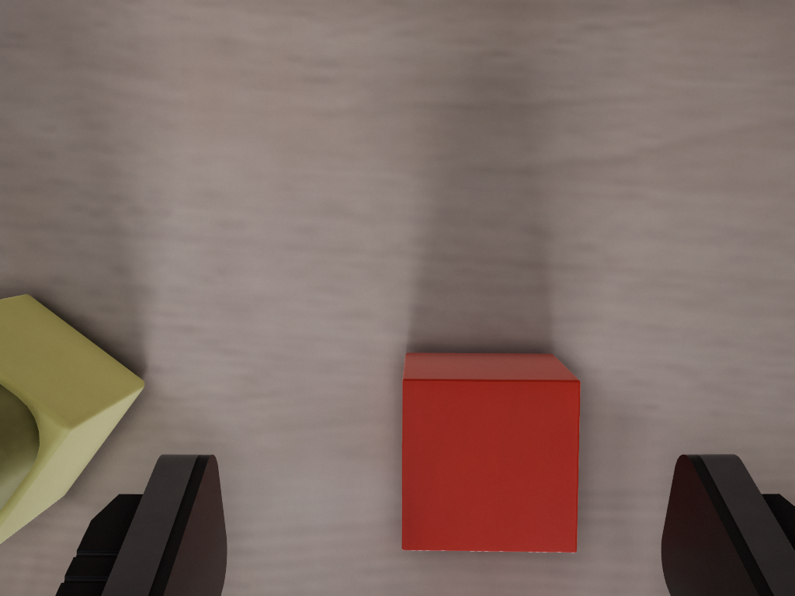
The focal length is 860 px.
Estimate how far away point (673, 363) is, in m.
0.173
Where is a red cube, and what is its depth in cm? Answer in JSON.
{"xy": [487, 497], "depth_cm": 14.6}
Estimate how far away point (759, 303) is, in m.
0.172
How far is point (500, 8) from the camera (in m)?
0.168
